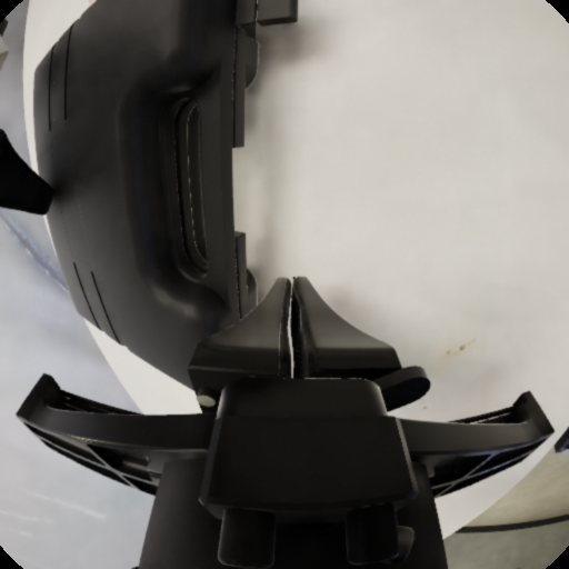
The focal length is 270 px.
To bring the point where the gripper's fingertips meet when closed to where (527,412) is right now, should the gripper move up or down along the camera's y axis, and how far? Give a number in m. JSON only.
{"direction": "down", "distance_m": 0.036}

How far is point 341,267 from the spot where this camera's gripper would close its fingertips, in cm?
3.6

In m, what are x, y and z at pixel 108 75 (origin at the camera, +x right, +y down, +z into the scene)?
(-0.083, -0.099, 0.078)

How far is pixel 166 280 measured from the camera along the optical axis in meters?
0.135

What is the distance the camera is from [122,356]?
0.372 meters

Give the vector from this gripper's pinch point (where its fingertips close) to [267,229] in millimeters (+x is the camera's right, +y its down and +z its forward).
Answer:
(-13, -36, 27)

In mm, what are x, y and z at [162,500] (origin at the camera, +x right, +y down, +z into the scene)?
(-18, 32, 28)

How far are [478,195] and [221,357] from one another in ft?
0.407

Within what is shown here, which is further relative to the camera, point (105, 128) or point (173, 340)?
point (173, 340)

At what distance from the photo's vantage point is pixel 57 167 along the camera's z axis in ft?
0.420

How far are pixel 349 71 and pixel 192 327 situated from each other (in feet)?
0.481

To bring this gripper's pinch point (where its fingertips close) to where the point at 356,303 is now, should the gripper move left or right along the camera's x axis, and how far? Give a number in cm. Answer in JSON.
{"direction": "right", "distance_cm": 3.8}

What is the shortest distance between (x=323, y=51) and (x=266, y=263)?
0.126m

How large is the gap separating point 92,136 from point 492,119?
7.63 inches

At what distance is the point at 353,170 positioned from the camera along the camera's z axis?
117mm

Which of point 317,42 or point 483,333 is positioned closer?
point 317,42

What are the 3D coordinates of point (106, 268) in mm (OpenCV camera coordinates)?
(-115, -10, 145)

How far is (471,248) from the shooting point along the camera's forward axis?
0.107 metres

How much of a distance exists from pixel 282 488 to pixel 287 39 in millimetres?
160

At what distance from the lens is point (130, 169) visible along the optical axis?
10.3 centimetres

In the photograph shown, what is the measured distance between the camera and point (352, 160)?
115 millimetres

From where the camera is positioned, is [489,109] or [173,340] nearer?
[489,109]

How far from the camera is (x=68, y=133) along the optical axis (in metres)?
0.108

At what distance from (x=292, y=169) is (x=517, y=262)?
127 mm

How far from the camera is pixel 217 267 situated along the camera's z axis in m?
0.129
